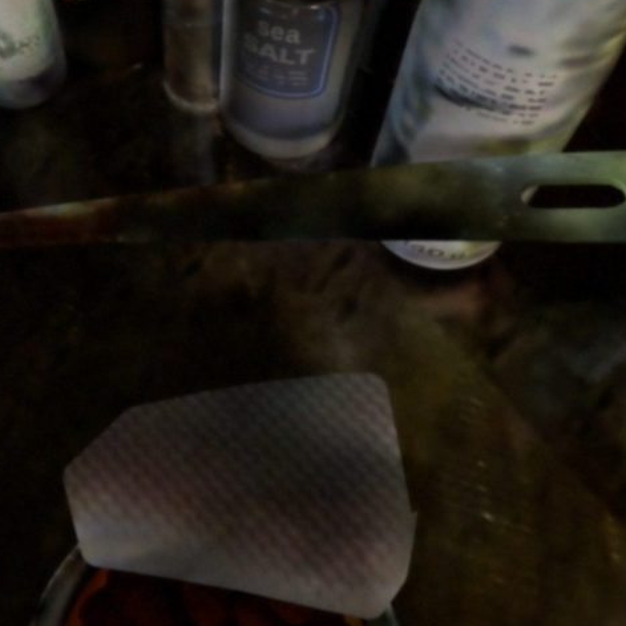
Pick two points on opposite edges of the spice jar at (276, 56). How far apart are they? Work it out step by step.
True span ≈ 4.5 cm
Opposite edges: (222, 50), (357, 66)
Span in pixels = sqrt((357 - 222)^2 + (66 - 50)^2) = 136 px
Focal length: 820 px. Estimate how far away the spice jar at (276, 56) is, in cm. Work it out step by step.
Distance = focal length * true span / span in pixels = 820 * 4.5 / 136 = 27.1 cm
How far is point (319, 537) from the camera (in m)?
0.181
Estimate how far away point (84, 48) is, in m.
0.320
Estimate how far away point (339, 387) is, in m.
0.194
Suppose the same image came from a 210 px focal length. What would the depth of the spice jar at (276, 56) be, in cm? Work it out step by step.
Distance = focal length * true span / span in pixels = 210 * 4.5 / 136 = 6.9 cm
